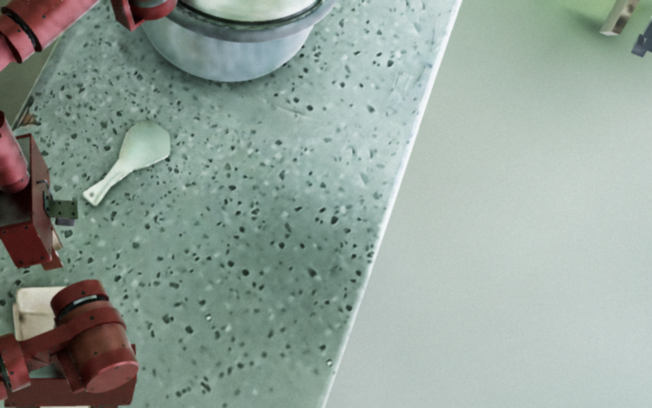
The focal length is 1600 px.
What distance separates the rice cooker pot seen at x=220, y=57 from the camera?
Options: 124 centimeters | 71 centimeters | 41 centimeters | 217 centimeters
Answer: 217 centimeters
Is the spot at x=28, y=25 out past 100 centimeters from the camera?
Options: No | Yes
Answer: Yes
Could you check which is nearer to the camera, the spot at x=169, y=15 or the spot at x=47, y=366?
Options: the spot at x=169, y=15 | the spot at x=47, y=366
Answer: the spot at x=47, y=366
